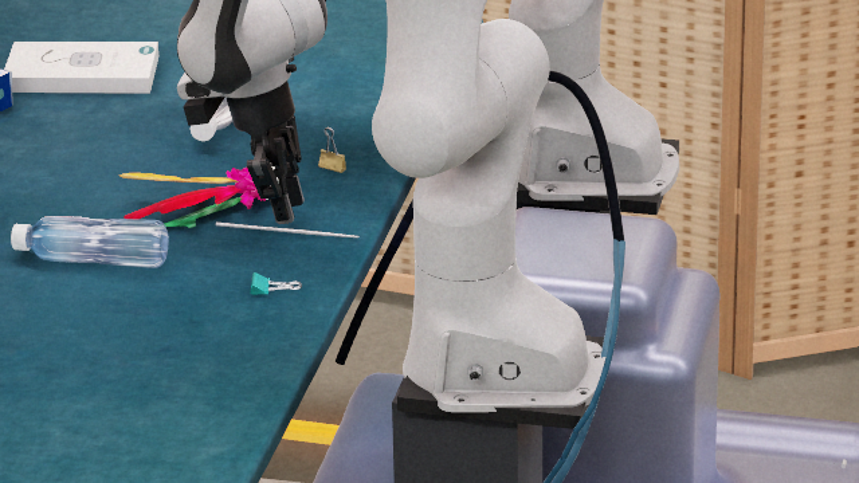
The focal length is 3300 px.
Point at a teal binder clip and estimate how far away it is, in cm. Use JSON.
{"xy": [258, 281], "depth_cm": 383.1}
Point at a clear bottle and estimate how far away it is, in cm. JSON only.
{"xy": [94, 235], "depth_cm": 386.0}
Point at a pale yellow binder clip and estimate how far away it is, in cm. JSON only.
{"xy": [333, 161], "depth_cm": 409.0}
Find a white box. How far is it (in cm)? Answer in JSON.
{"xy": [66, 58], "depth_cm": 434.1}
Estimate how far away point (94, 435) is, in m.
3.56
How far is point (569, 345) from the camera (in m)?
3.57
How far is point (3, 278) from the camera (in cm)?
386.7
